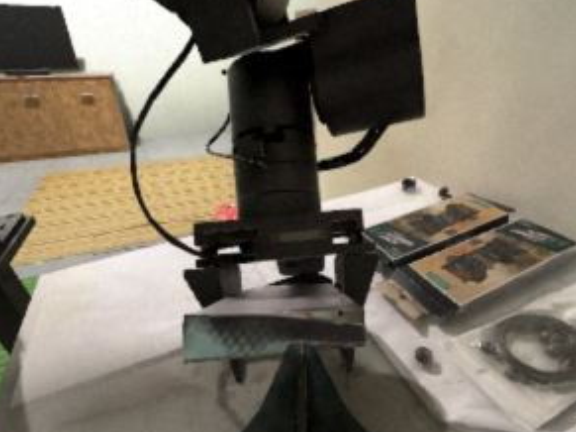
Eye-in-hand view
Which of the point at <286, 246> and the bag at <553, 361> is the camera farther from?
bag at <553, 361>
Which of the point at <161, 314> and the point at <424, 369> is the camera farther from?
point at <161, 314>
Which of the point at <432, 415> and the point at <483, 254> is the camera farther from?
point at <483, 254>
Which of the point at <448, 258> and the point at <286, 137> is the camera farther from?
point at <448, 258>
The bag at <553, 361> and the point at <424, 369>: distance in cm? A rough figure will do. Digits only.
9
